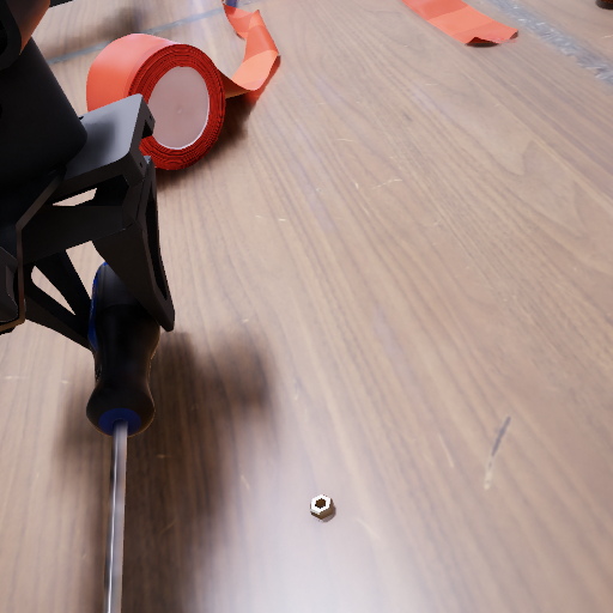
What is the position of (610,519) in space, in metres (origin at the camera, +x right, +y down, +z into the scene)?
(0.109, 0.077, 0.288)

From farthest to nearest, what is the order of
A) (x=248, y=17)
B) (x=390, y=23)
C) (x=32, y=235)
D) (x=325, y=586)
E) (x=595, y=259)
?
1. (x=248, y=17)
2. (x=390, y=23)
3. (x=595, y=259)
4. (x=32, y=235)
5. (x=325, y=586)

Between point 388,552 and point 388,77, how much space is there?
422mm

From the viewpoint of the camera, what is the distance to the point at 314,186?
1.701 ft

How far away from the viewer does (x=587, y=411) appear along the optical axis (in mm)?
327

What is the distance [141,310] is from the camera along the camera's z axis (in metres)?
0.37

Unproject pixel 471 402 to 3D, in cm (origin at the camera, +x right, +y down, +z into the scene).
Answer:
(7.1, 4.2, 34.5)

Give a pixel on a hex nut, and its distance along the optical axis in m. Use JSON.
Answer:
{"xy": [314, 511], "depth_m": 0.315}

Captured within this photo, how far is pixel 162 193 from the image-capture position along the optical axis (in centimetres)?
55.9

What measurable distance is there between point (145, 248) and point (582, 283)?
20.9cm

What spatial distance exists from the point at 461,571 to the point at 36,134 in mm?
228

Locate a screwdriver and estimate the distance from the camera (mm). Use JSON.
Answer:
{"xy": [116, 401], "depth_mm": 325}

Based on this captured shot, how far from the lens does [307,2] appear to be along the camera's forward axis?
800 millimetres

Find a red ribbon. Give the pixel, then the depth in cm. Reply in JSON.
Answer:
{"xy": [181, 121], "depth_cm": 56.3}

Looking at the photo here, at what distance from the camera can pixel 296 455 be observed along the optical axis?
1.133 ft

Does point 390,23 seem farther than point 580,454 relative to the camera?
Yes

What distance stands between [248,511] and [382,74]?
1.340 feet

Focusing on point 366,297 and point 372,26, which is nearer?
point 366,297

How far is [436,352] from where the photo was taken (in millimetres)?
374

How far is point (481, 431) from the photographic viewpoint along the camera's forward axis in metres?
0.33
